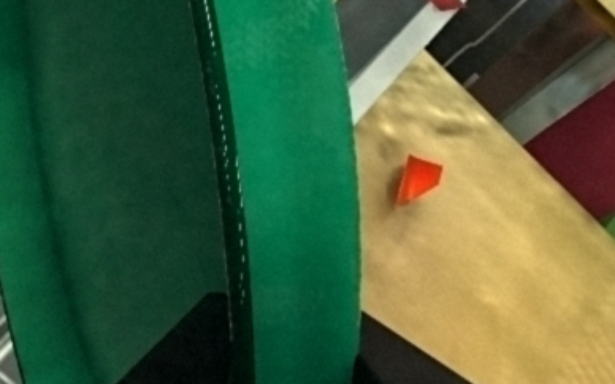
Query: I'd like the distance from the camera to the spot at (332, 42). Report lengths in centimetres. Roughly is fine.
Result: About 8 cm
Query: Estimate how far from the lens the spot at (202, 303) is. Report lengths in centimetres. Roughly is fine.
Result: About 10 cm
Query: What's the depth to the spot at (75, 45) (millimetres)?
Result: About 170 mm
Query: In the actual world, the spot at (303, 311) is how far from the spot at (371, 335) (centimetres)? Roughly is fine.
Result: About 2 cm
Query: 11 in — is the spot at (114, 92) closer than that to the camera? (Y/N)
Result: Y
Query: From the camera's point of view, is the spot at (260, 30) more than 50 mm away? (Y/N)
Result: Y
